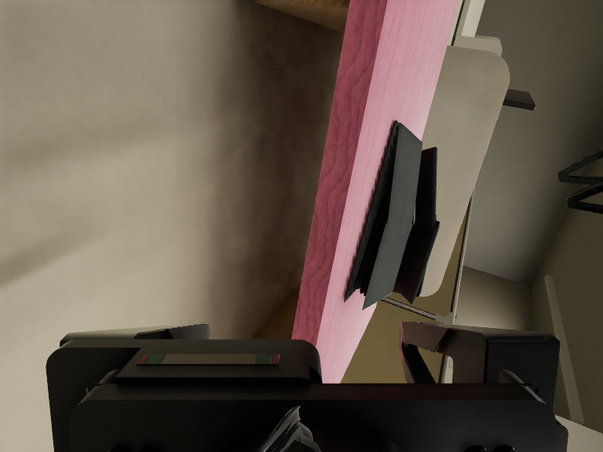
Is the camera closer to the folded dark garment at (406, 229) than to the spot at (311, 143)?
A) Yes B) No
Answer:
A) Yes
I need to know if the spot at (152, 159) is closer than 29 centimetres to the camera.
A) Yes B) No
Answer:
A) Yes
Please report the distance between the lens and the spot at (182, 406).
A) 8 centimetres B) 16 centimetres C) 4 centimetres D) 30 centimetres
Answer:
A) 8 centimetres
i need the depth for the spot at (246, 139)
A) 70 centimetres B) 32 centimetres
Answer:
B) 32 centimetres
